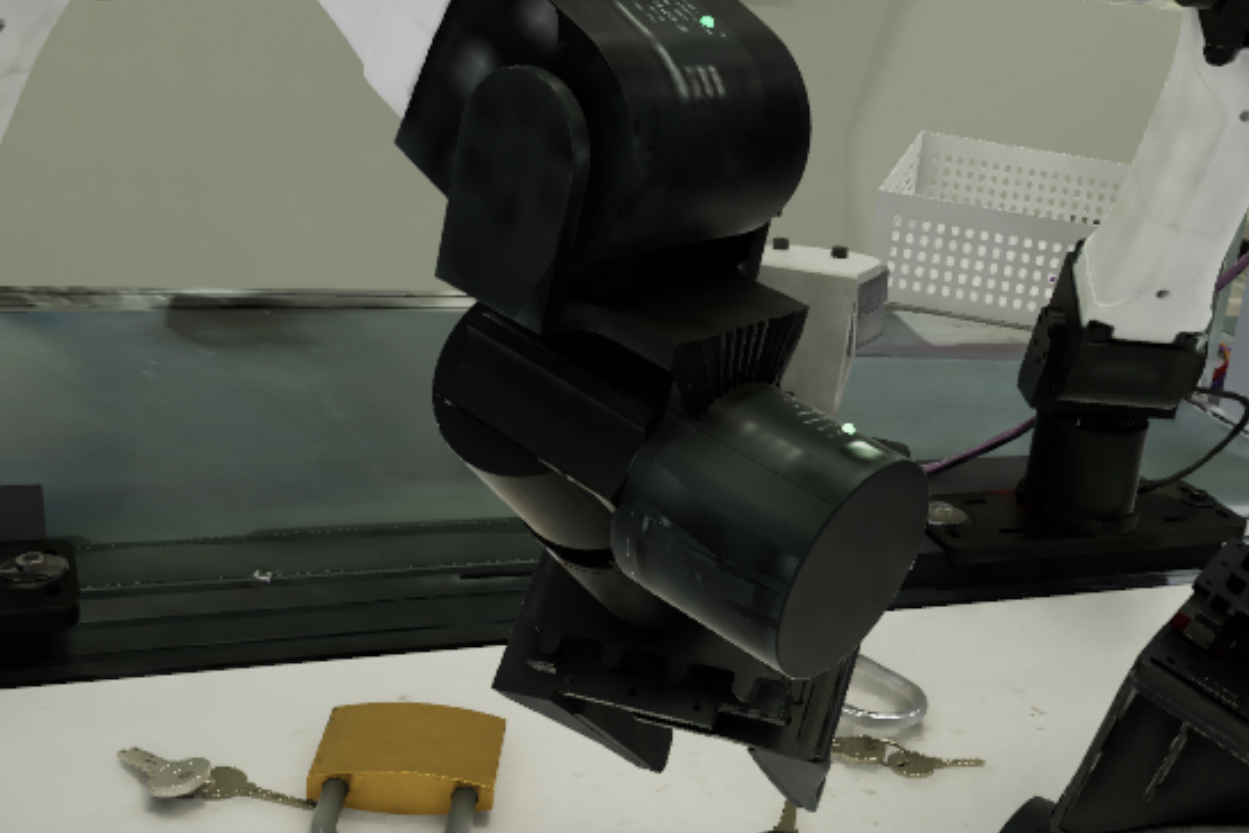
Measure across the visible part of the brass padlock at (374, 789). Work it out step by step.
Actual span ≈ 6.9 cm
Opposite edges: (306, 789), (496, 789)
Span in the image = 496 - 306 = 190 px
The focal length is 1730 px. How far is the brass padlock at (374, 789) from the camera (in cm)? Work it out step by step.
Depth = focal length · actual span / span in the image = 1730 · 6.9 / 190 = 62.8 cm
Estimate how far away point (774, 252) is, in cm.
54.1
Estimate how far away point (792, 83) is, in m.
0.41
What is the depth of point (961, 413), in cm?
120.2
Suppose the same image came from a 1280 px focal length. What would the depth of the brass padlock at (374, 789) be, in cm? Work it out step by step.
Depth = focal length · actual span / span in the image = 1280 · 6.9 / 190 = 46.5 cm
